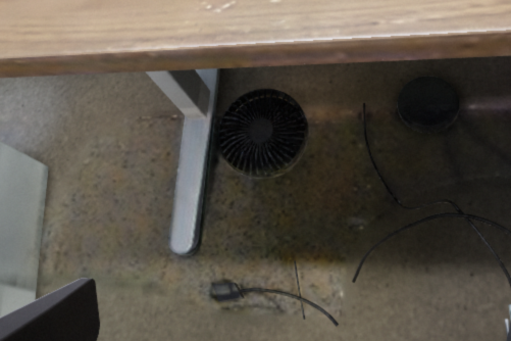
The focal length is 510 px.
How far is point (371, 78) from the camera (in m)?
1.246
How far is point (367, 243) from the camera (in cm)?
107.3
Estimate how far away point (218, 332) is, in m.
1.047
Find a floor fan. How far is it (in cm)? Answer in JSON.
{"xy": [282, 130], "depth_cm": 116.5}
